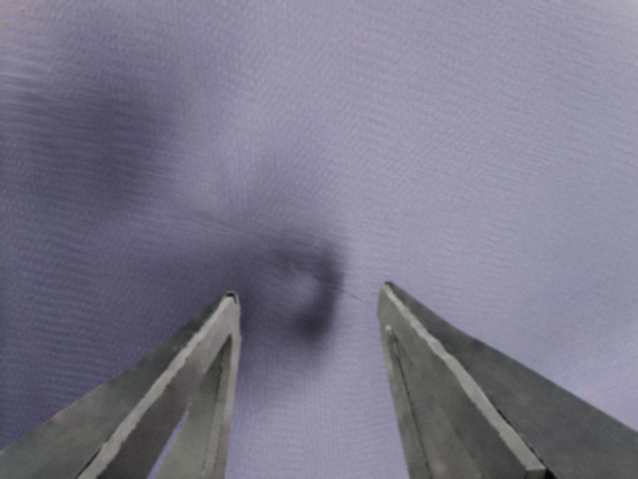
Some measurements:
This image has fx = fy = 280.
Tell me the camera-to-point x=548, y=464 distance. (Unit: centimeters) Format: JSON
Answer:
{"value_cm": 3.4}
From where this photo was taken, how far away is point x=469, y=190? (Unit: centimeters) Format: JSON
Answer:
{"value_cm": 12.2}
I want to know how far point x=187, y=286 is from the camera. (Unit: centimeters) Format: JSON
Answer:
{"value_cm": 12.1}
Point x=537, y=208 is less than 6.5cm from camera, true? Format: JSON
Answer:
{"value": false}
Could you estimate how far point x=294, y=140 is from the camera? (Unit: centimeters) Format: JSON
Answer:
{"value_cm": 11.9}
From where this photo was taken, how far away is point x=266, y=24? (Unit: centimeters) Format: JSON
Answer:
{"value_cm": 11.6}
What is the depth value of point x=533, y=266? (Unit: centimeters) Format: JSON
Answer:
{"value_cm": 13.5}
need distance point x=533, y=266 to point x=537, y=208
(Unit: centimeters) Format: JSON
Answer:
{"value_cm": 2.9}
